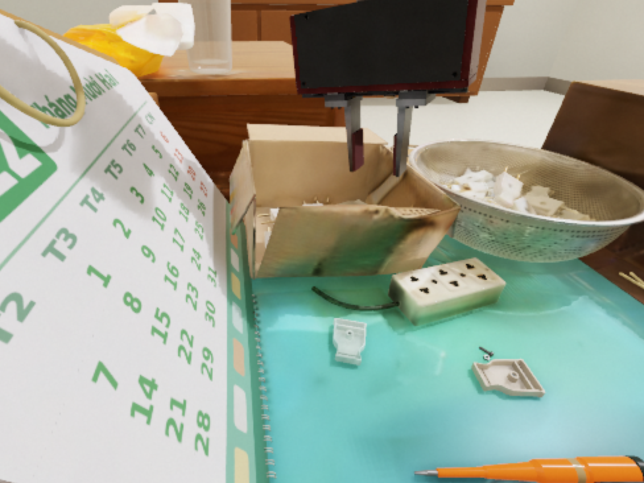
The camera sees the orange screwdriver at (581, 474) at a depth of 23.9 cm.
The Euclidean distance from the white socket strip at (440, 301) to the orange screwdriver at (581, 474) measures 13.0 cm.
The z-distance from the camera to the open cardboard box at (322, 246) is 33.3 cm.
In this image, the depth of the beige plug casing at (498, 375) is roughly 30.0 cm.
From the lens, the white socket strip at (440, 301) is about 32.5 cm away.
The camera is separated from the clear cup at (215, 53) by 45.7 cm.
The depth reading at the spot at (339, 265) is 36.0 cm.
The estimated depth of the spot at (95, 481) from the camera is 11.1 cm.
